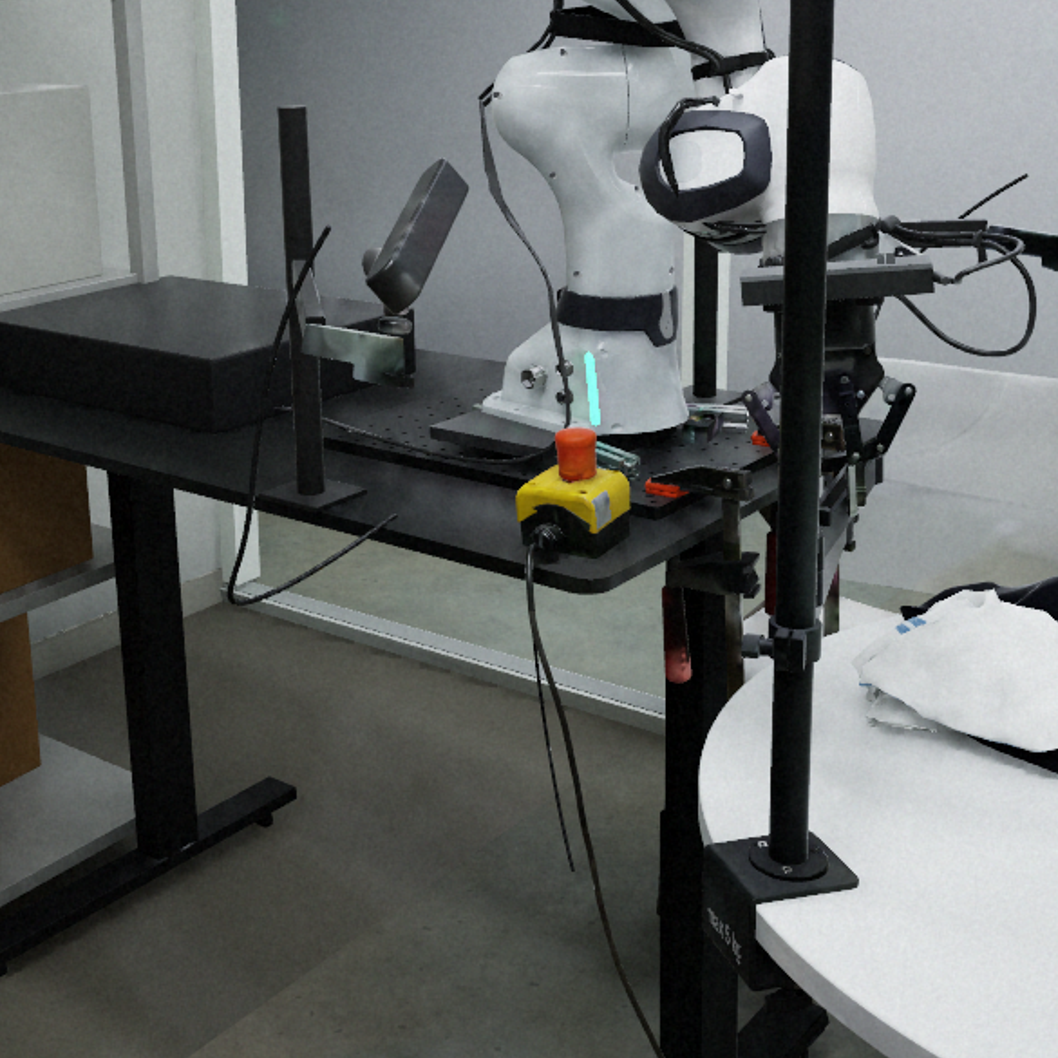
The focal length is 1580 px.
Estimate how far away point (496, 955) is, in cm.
224.4
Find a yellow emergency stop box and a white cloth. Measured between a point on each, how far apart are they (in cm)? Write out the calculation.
Yellow emergency stop box: at (595, 509), depth: about 137.4 cm
White cloth: at (991, 673), depth: about 132.3 cm
Offset across the image: about 35.1 cm
Depth offset = 137.4 - 132.3 = 5.1 cm
Distance = sqrt(offset across the image^2 + depth offset^2) = sqrt(35.1^2 + 5.1^2) = 35.5 cm
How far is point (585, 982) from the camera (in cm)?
217.8
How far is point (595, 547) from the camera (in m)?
1.382
